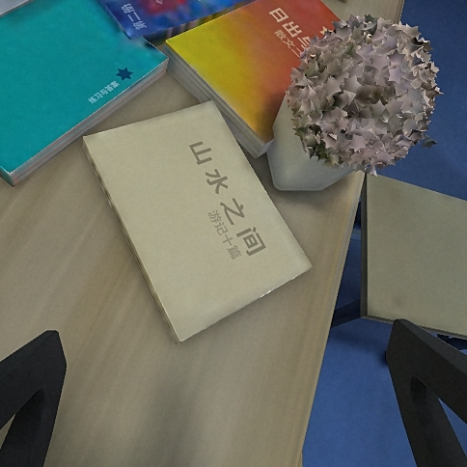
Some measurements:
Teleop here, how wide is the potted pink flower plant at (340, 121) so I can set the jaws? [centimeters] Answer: Something like 13.5 cm.
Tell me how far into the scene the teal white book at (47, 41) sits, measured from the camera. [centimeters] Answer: About 39.3 cm from the camera.
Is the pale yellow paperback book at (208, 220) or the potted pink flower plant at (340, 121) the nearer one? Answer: The nearer one is the potted pink flower plant.
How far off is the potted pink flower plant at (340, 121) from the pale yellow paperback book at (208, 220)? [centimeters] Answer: The distance is about 13.7 cm.
